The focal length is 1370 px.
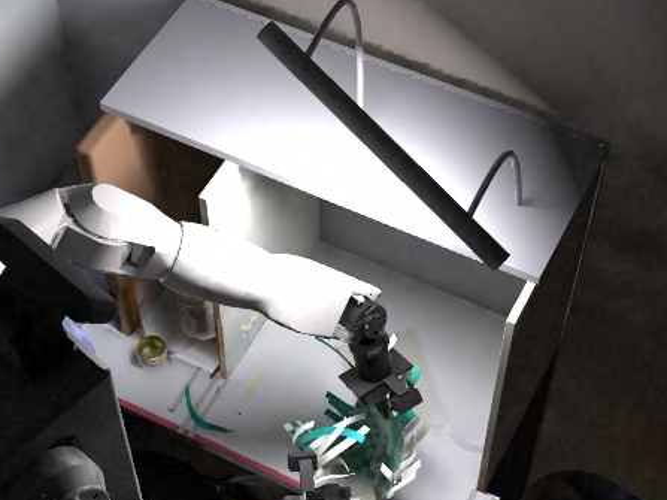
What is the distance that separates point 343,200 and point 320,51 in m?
0.32

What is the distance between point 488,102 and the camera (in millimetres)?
2189

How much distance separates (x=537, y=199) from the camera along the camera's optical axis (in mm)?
2069

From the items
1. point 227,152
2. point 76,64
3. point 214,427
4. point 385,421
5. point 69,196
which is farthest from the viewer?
point 76,64

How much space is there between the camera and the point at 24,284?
4.621ft

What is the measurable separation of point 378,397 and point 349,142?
40.4 centimetres

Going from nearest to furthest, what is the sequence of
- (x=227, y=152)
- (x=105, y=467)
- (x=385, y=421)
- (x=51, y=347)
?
1. (x=51, y=347)
2. (x=105, y=467)
3. (x=227, y=152)
4. (x=385, y=421)

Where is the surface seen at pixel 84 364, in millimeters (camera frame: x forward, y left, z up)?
(1452, 265, -122)

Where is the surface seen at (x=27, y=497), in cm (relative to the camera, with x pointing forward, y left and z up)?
(141.0, 31.6, -25.6)

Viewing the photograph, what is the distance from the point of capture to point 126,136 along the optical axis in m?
2.23

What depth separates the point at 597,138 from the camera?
2.14 meters

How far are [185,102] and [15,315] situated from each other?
2.783 ft

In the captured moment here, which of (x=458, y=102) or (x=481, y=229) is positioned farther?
(x=458, y=102)

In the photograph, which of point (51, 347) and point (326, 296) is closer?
point (51, 347)

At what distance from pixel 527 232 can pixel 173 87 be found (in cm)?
61.8

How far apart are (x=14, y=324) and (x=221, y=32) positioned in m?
1.00

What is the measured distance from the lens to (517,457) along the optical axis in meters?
2.66

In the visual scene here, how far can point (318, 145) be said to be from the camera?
7.003 feet

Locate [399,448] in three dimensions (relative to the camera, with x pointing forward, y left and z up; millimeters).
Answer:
(2215, -106, -321)

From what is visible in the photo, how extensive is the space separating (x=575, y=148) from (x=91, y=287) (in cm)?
97.7

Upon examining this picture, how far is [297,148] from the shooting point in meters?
2.13

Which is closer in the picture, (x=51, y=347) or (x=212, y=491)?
(x=51, y=347)

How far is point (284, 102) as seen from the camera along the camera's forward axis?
7.185 feet
